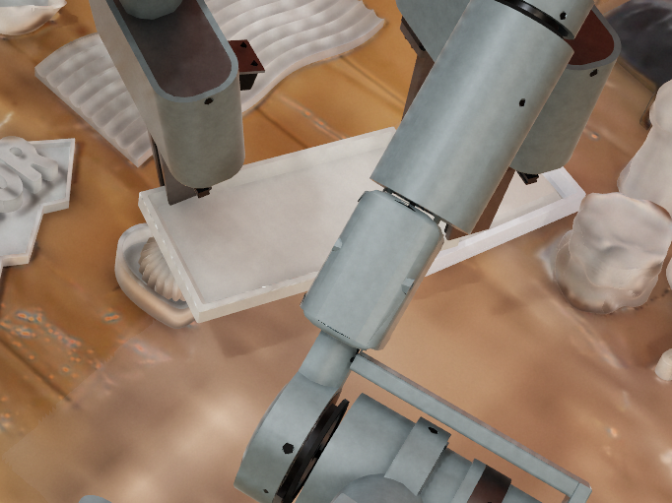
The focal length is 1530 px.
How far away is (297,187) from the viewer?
101.9 cm

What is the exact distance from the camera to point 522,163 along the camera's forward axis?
82.2cm

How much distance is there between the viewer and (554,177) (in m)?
1.149

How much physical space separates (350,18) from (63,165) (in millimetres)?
278

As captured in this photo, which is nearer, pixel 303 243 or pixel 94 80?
pixel 303 243

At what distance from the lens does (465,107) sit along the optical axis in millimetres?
676

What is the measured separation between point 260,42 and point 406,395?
1.839 feet

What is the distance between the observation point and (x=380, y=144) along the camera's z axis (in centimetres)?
105.2

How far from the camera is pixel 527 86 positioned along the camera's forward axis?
0.679m

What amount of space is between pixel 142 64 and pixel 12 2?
0.396 metres

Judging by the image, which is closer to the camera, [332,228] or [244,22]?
[332,228]

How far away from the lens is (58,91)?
1.125 m

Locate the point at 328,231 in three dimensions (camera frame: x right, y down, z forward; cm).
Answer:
(-0.5, -1.3, 100.0)

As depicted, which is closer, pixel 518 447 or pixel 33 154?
pixel 518 447

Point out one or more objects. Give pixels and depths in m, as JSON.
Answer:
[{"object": "white lumpy container", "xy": [623, 228], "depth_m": 1.068}]

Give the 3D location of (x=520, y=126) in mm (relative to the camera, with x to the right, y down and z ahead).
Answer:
(83, -56, 686)

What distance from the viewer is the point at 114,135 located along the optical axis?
1.108 meters

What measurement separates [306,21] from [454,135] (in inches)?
21.93
